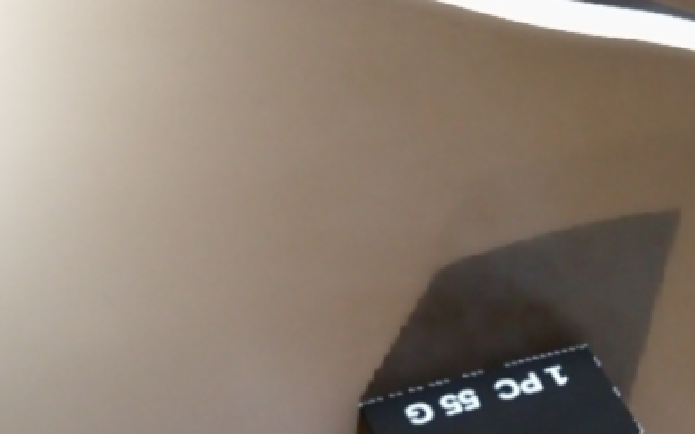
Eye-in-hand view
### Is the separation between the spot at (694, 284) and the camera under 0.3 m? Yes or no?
Yes

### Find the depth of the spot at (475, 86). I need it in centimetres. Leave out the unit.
15

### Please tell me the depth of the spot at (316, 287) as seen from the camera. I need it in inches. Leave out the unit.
7

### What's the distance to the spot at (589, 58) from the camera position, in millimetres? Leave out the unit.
156

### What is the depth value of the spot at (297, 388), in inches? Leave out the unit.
7

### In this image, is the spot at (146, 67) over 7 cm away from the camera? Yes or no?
Yes

